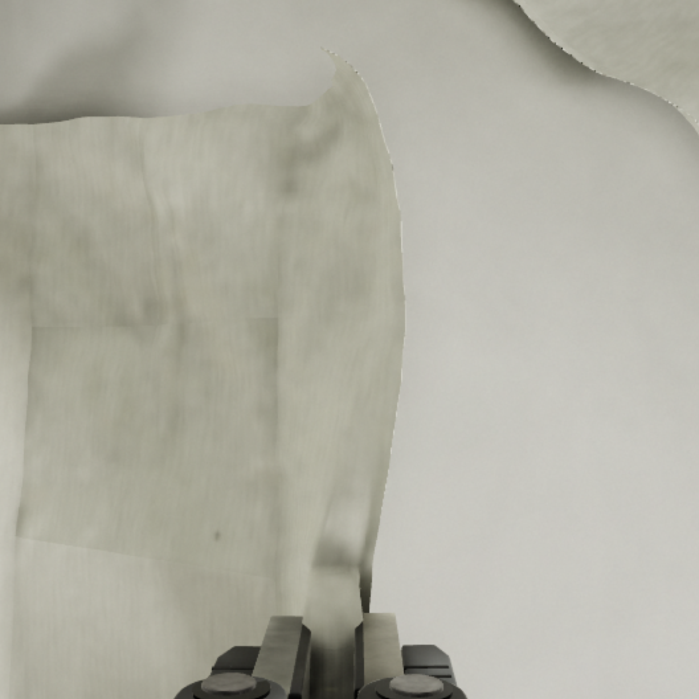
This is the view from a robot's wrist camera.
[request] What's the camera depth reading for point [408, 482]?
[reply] 23.2cm.
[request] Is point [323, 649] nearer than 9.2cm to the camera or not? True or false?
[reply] false
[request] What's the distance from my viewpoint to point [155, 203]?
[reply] I'd estimate 20.5cm.
